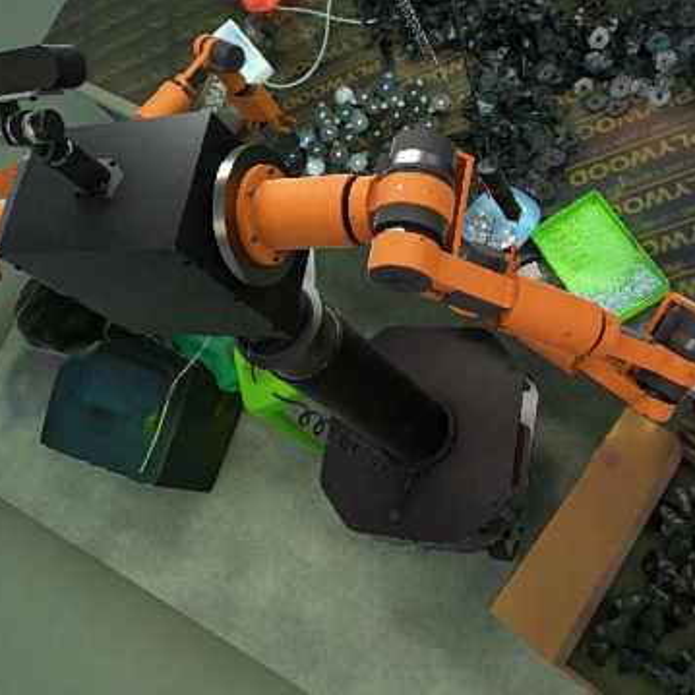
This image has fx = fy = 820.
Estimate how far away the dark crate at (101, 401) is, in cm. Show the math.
Actual size ≈ 57.9 cm
Opposite edges: (56, 376), (230, 442)
Size in the image = √((230 − 56)² + (442 − 376)²) = 186 px
Depth = focal length × actual size / size in the image = 820 × 57.9 / 186 = 255.3 cm
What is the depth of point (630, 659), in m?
1.44
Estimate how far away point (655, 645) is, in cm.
136.8
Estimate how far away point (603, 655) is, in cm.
146.2
